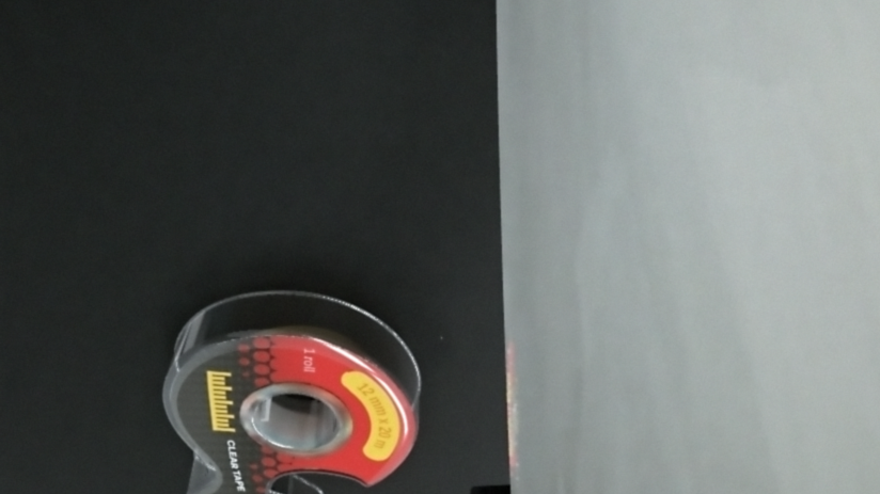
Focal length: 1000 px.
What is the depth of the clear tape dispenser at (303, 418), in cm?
26.9
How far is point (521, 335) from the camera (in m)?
0.104
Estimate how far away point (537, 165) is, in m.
0.106
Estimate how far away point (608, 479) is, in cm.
8.5
